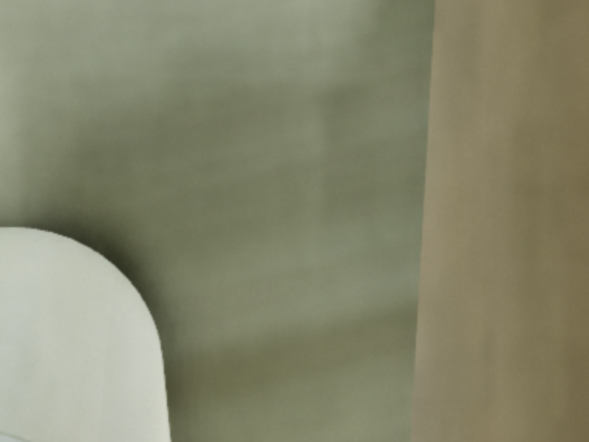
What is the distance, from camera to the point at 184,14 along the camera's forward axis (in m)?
0.221

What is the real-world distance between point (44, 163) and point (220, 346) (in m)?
0.043

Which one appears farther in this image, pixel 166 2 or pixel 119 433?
pixel 166 2

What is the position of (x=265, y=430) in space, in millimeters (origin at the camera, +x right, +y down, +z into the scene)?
(-5, 36, 238)

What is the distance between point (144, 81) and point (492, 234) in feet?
0.374

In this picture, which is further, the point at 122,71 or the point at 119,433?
the point at 122,71

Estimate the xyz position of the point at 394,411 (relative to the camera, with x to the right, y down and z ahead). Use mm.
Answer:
(18, 33, 240)

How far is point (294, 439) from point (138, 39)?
0.074 meters

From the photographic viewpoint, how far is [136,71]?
0.729 feet

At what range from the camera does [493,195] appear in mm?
119

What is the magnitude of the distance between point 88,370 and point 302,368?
72mm

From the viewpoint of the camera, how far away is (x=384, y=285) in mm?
235

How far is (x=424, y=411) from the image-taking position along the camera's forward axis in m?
0.148

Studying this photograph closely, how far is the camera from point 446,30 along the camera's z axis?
5.45 inches

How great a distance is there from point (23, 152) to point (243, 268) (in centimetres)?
4.1

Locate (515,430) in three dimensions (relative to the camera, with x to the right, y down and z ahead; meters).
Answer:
(0.018, 0.017, 0.111)

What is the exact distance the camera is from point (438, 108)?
0.142 meters

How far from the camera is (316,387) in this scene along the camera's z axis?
0.238 metres

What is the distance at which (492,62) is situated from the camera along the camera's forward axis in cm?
12.0

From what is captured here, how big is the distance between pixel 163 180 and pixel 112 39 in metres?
0.025

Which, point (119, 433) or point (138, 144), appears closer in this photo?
point (119, 433)
